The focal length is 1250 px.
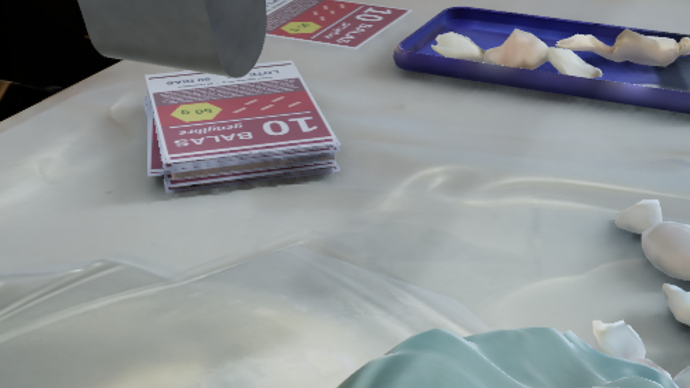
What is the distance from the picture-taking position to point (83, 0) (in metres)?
0.265

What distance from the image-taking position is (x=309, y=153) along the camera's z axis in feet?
1.618

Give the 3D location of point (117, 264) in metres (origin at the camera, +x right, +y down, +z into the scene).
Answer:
(-0.079, 0.025, 0.436)

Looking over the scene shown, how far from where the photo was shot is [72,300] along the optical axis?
0.409m

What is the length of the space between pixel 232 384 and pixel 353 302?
58 millimetres

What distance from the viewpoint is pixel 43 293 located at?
1.359 ft

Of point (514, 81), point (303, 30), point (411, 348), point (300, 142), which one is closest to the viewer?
point (411, 348)

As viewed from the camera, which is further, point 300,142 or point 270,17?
point 270,17

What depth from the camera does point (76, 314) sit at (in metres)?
0.400

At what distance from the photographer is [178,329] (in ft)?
1.282

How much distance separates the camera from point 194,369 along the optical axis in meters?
0.370

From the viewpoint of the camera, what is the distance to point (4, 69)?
1784 millimetres

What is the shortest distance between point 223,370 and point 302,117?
16.6 cm

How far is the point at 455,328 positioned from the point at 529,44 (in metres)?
0.225

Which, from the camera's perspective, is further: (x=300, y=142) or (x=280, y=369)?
(x=300, y=142)

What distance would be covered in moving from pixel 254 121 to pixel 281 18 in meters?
0.175

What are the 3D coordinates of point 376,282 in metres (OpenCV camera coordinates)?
(0.011, 0.030, 0.419)

